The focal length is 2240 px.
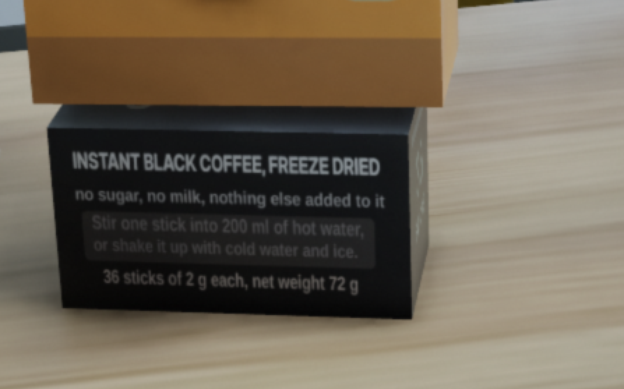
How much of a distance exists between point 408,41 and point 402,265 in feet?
0.283

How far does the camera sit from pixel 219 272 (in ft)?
2.725

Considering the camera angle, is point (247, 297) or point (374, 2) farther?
point (247, 297)

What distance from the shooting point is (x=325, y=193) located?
812 mm

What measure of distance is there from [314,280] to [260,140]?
0.058 meters

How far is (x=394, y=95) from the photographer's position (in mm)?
795

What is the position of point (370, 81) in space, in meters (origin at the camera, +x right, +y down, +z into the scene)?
(0.021, -0.040, 0.794)

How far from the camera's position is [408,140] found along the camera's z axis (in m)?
0.799

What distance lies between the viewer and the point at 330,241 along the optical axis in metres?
0.819

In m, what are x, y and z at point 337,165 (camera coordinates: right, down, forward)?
(0.009, -0.011, 0.807)

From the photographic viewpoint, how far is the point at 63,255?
0.837 metres

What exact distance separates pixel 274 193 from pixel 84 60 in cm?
8.4

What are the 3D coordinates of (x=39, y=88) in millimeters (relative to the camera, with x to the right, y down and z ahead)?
(-99, -39, 813)

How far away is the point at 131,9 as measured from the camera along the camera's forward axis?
0.796 metres

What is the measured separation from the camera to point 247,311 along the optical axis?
836 mm

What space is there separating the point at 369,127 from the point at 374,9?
4.6 cm

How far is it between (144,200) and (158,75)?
4.9cm

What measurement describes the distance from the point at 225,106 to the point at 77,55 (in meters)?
0.060

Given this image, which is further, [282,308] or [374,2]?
[282,308]

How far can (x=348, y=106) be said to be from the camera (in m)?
0.826
